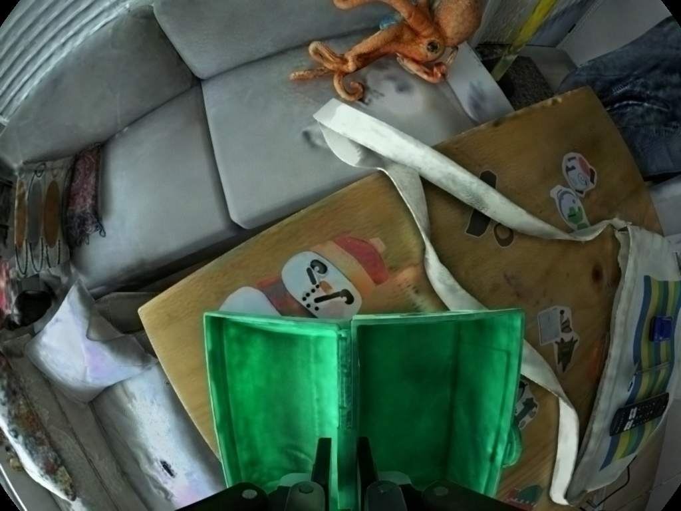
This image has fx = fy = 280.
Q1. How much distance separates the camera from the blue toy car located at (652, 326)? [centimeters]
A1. 18.2 cm

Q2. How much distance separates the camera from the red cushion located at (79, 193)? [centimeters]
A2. 70.0 cm

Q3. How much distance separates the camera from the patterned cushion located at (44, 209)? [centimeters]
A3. 64.2 cm

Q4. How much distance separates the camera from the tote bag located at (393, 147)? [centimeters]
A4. 19.9 cm

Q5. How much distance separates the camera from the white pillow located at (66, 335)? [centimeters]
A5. 58.7 cm

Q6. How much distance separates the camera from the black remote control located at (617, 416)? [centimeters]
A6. 16.8 cm

